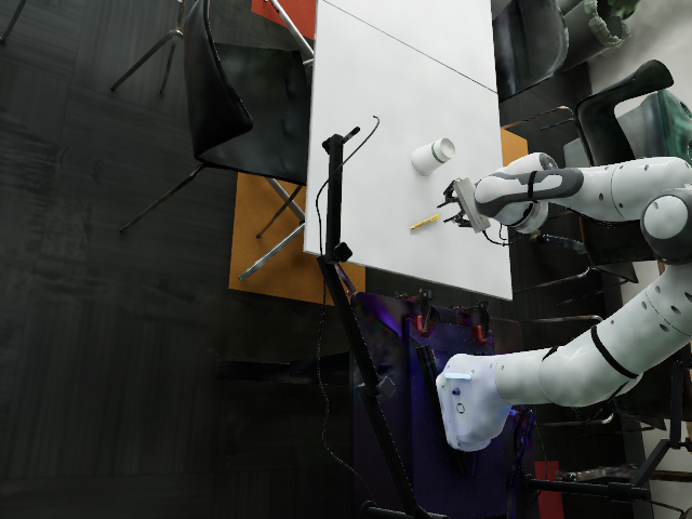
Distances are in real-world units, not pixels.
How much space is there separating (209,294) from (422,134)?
0.908m

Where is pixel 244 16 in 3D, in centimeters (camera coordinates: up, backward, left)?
(102.6, -230.8, 42.7)

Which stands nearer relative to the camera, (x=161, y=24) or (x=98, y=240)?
(x=98, y=240)

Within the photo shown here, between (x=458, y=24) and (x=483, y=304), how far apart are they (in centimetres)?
106.1

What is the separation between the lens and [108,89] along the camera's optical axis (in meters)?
1.887

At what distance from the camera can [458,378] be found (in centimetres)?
124.0

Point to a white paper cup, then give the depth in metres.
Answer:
[431, 156], 1.552 metres

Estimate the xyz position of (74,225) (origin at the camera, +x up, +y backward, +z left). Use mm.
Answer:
(107, -1714, 854)

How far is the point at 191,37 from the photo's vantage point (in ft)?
4.638

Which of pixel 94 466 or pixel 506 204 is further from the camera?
pixel 94 466

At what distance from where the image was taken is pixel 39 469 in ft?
4.944

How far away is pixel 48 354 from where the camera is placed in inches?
62.48

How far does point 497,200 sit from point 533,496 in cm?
81.2

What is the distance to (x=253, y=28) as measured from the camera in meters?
2.319

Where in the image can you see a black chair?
[227,120]

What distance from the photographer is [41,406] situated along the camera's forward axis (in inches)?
60.88

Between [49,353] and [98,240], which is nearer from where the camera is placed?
[49,353]

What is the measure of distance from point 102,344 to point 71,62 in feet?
3.129

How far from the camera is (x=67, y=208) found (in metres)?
1.715
